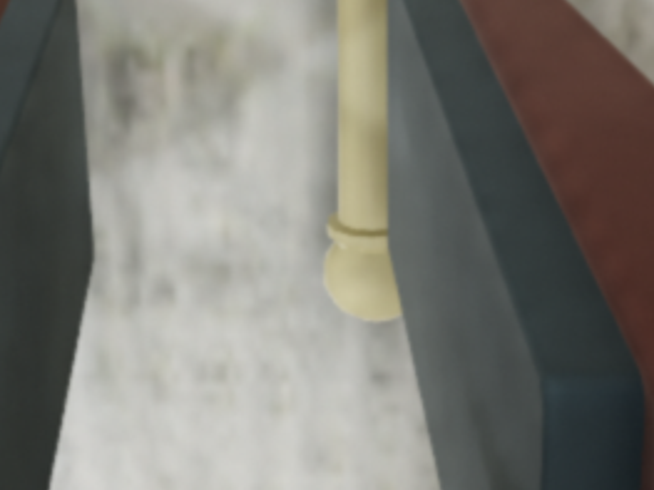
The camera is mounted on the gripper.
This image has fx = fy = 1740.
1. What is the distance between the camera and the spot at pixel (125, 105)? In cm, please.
Approx. 12.0 centimeters.
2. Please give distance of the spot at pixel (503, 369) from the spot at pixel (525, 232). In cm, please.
Approx. 0.6 centimeters.
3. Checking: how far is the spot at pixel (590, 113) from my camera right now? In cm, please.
Approx. 7.4 centimeters.
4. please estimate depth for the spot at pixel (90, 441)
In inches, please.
Approx. 5.2 inches.
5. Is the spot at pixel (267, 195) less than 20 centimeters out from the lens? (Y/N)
Y.
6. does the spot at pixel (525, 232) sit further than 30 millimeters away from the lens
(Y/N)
Y.
